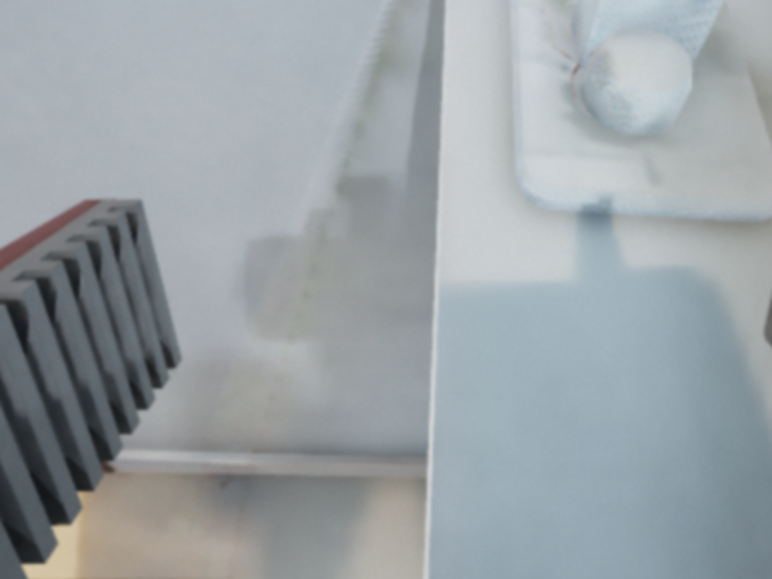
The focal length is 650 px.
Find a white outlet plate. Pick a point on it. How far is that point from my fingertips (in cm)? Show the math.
Where the fingertips would meet: pixel (473, 274), depth ≈ 7.5 cm
White outlet plate: pixel (664, 79), depth ≈ 14.7 cm
Ahead = object depth - fingertip depth = 14.7 - 7.5 = 7.2 cm
Right of the fingertips ≈ 4.4 cm
Down from the fingertips ≈ -4.8 cm
Total distance = sqrt(ahead^2 + right^2 + down^2) = sqrt(7.2^2 + 4.4^2 + (-4.8)^2) = 9.7 cm
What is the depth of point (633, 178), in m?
0.149
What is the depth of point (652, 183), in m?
0.149
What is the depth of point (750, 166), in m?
0.154
